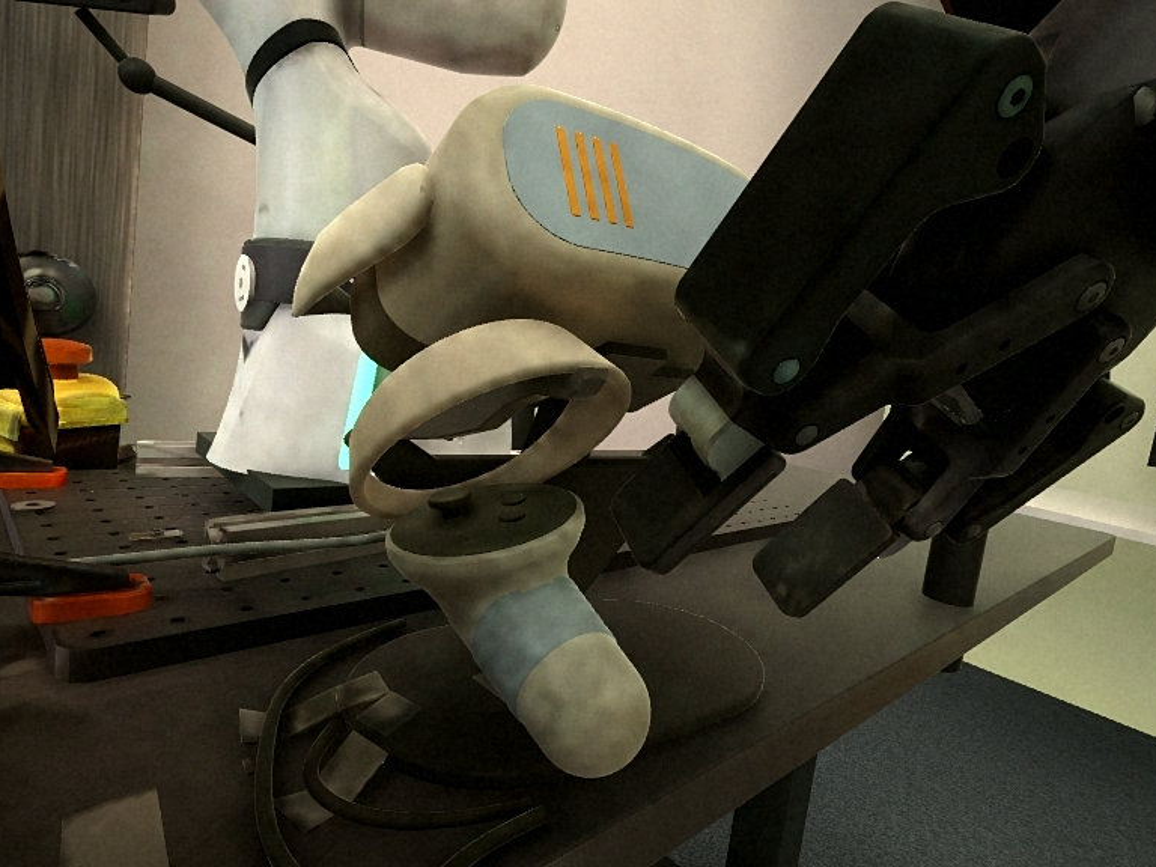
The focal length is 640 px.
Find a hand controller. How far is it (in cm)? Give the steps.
Location: (486, 589)
Endpoints: (482, 325), (506, 704)
Size in the image = √((506 − 482)² + (704 − 325)²) = 380 px
Real size ≈ 10.7 cm
Distance from the camera = focal length × real size ÷ size in the image = 640 × 10.7 ÷ 380 = 18.0 cm
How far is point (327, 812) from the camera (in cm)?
18.1
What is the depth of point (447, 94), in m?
1.137
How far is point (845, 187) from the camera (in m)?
0.095
